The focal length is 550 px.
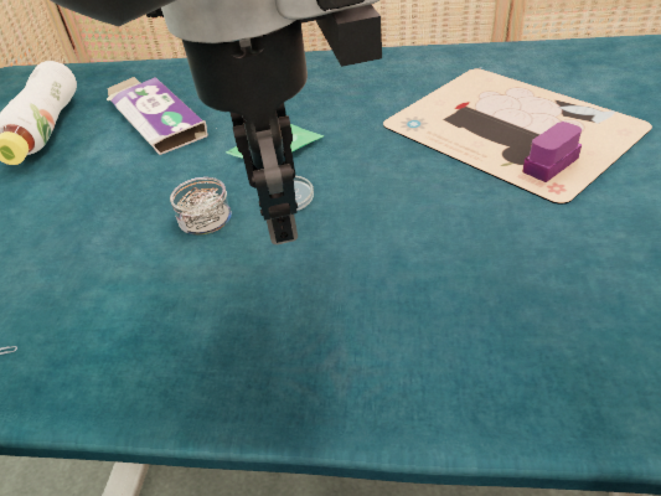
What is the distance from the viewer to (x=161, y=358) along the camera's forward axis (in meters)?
0.47

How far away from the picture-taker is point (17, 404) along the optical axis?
44.3cm

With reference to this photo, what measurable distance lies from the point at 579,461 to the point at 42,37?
1.28m

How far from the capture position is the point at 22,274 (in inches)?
22.09

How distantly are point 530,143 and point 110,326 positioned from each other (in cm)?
50.3

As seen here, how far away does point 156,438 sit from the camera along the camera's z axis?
0.41 m

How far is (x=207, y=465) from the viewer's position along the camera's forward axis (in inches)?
16.28

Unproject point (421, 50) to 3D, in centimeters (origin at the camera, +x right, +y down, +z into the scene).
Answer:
(14.4, -31.4, 87.8)

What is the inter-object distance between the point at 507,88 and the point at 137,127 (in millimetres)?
510

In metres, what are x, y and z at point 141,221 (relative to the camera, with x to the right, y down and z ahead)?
(-0.213, -0.030, 0.611)

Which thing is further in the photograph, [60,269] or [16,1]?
[16,1]

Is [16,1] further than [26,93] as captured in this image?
Yes

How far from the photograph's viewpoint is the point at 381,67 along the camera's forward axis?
845mm

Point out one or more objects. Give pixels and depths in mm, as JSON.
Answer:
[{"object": "clear container", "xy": [207, 225], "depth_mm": 578}, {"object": "purple block", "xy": [546, 164], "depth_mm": 587}, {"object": "purple open carton", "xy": [166, 134], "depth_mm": 707}, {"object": "white bottle", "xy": [37, 108], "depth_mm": 725}]

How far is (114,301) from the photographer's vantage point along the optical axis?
0.52 m

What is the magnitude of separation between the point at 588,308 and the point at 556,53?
503mm

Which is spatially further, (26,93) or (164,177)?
(26,93)

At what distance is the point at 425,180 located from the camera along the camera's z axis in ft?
2.04
